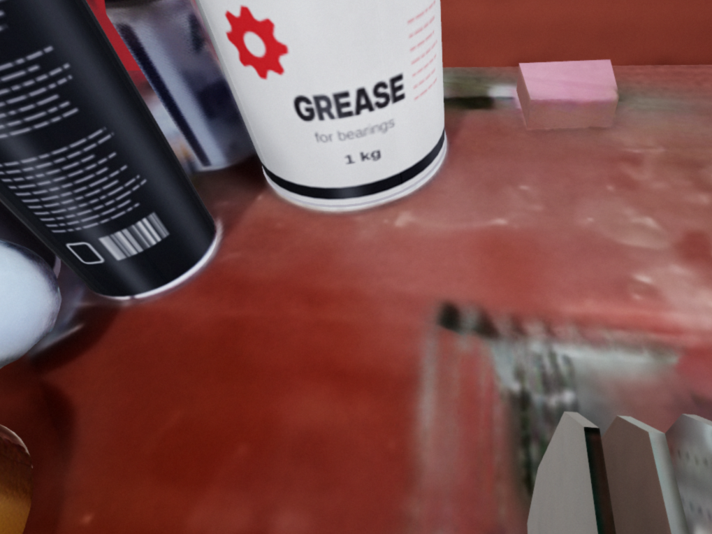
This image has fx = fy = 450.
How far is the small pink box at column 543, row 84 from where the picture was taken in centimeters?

Approximately 28 cm.

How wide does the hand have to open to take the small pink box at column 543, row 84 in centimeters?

6 cm wide.

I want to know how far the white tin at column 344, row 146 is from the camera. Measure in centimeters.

Close to 22 cm.

